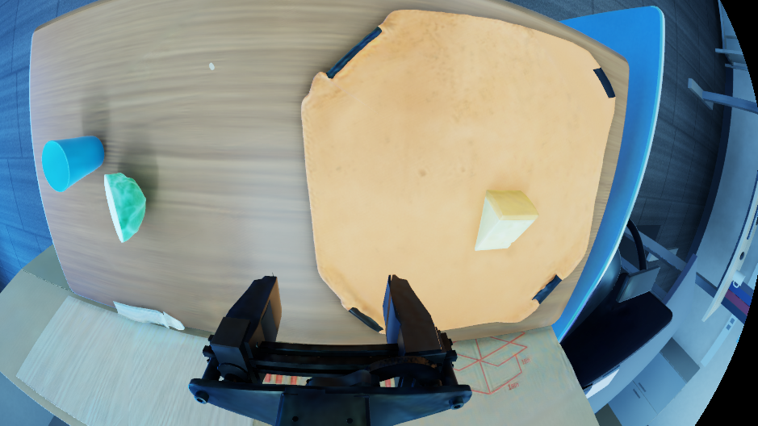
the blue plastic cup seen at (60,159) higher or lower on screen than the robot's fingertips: higher
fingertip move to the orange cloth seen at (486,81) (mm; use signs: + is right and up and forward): 114, 112, 94
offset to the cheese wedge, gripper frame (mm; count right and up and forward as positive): 129, 6, 68
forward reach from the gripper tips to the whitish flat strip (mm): 86
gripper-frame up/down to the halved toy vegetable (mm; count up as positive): 38
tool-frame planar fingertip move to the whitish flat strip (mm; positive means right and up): -206, -128
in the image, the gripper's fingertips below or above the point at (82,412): above
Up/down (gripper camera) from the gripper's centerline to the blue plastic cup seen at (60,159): up
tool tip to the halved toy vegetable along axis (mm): 52
